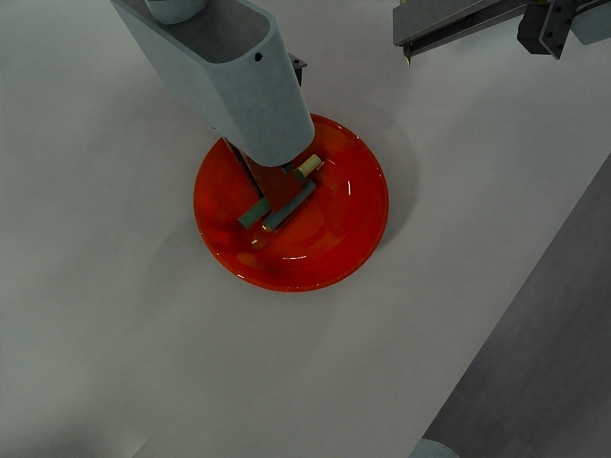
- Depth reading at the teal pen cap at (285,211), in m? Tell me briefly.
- Looks like 0.51m.
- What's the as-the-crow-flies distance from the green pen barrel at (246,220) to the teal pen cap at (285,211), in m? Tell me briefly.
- It's about 0.04m.
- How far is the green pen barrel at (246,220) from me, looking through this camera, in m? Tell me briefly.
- Roughly 0.50m.
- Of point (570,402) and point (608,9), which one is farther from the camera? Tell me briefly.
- I think point (570,402).
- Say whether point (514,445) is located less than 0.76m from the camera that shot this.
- No
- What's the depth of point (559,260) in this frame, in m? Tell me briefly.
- It's roughly 1.38m from the lens.
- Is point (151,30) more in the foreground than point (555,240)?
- Yes
